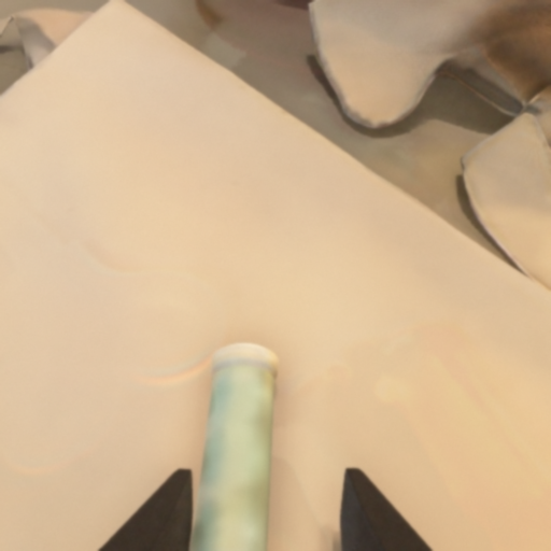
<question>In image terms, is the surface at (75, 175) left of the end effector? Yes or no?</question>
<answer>Yes.</answer>
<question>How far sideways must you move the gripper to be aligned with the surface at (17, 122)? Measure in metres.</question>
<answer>0.109 metres to the left.</answer>
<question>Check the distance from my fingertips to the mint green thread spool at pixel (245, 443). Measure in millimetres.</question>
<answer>Roughly 13 millimetres.</answer>
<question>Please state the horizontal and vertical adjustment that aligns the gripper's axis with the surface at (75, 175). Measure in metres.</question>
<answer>0.077 metres to the left, then 0.046 metres up.</answer>
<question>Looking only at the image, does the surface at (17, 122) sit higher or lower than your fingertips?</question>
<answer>Higher.</answer>
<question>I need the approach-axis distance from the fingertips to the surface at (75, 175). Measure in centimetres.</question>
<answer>Roughly 11.5 centimetres.</answer>
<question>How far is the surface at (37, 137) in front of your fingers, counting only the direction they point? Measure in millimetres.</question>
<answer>Roughly 135 millimetres.</answer>
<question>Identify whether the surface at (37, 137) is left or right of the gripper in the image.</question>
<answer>Left.</answer>
